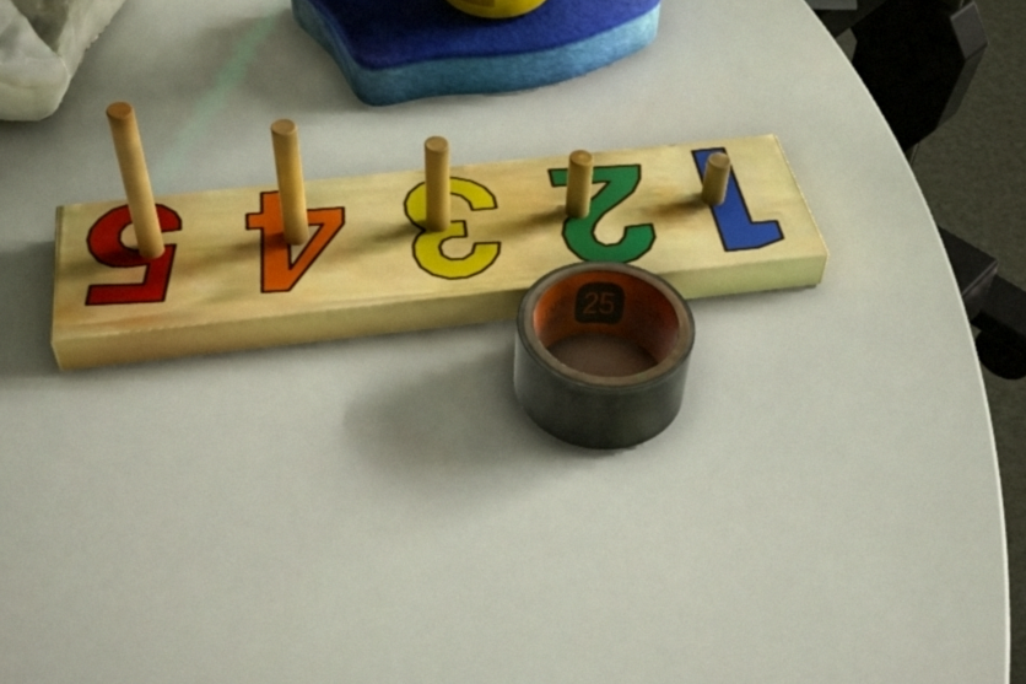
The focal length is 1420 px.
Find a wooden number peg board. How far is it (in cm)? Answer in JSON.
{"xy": [463, 224], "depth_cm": 41.1}
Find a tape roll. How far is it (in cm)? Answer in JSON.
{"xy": [599, 308], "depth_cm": 39.4}
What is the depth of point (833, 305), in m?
0.41
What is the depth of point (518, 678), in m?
0.33
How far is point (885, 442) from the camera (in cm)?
37.9
